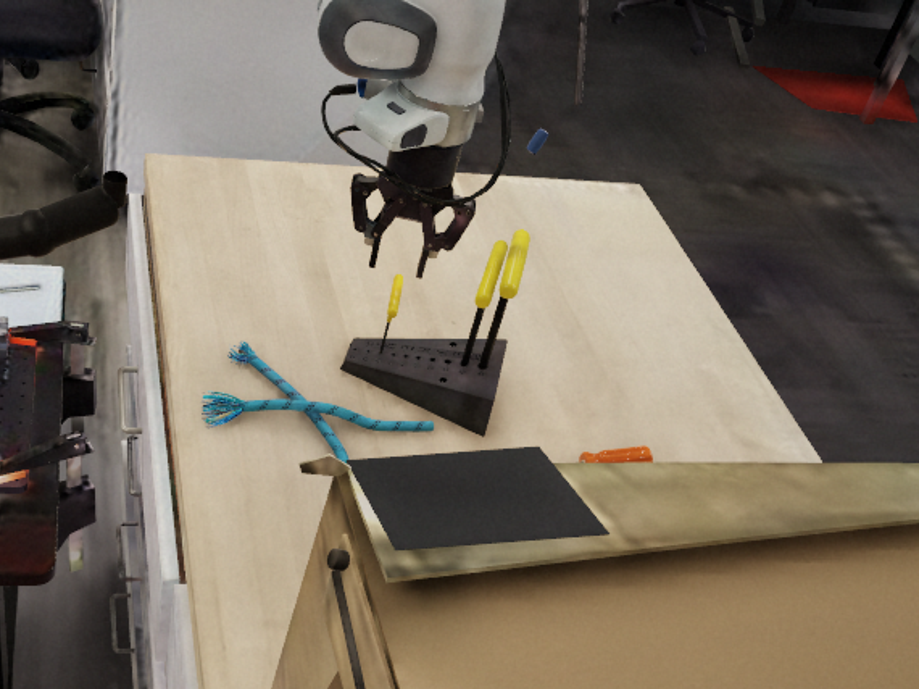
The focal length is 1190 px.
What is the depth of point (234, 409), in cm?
137.2
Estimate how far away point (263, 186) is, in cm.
176.9
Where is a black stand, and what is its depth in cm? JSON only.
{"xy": [416, 360], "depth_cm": 147.5}
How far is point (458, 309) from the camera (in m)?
1.625
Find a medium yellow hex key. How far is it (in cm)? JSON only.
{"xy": [482, 297], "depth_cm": 132.6}
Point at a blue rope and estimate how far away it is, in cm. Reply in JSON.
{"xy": [226, 407], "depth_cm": 137.1}
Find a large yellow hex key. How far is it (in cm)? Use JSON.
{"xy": [521, 234], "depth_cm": 138.6}
